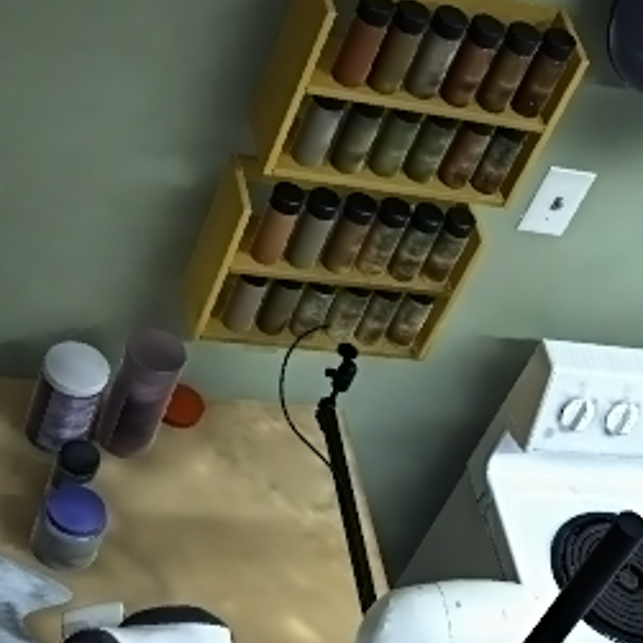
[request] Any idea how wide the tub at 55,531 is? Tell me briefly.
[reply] The width of the tub at 55,531 is 8 cm.
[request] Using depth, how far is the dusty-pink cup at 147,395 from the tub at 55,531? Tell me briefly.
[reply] Between the dusty-pink cup at 147,395 and the tub at 55,531, the distance is 22 cm.
